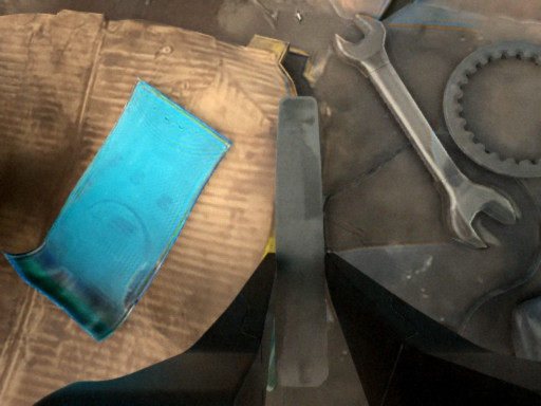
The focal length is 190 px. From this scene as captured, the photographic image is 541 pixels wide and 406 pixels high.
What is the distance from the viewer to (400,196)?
6.36 inches

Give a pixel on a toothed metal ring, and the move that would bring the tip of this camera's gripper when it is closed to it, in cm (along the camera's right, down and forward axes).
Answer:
(453,86), offset (14.2, -12.9, 6.4)

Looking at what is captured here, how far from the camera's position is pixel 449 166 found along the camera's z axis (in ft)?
0.506

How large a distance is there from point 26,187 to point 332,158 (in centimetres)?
25.2

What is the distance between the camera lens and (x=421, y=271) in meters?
0.154

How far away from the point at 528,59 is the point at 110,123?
1.175ft

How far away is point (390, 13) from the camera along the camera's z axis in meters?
0.172

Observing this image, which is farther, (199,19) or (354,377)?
(199,19)

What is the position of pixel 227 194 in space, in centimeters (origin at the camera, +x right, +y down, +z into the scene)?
(-3.0, -0.6, 13.7)

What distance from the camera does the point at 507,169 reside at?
15.4 cm

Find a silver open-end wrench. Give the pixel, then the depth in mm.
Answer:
[387, 81], 162 mm

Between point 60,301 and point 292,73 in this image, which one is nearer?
point 60,301

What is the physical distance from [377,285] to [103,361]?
196mm

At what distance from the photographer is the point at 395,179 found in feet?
0.534

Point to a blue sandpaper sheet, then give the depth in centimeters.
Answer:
(93, 281), 14.3 centimeters

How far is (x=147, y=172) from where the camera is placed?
0.460 feet

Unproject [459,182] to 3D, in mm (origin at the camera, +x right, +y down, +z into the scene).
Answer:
(149, -16, 152)

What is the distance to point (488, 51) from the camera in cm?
16.4

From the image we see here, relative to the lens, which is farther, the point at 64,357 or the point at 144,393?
the point at 64,357

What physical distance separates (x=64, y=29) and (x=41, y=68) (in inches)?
1.54

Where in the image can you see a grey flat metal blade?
(301,129)
